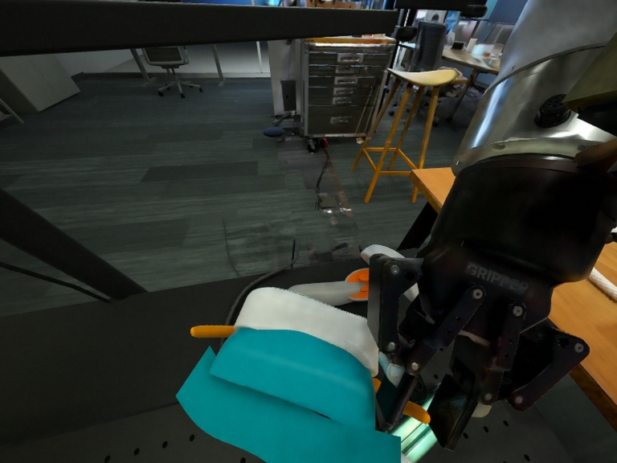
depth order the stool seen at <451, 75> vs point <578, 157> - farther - the stool seen at <451, 75>
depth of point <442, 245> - 12.2cm
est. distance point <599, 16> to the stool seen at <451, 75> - 147.1cm
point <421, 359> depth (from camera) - 12.0cm
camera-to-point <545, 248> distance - 9.3cm
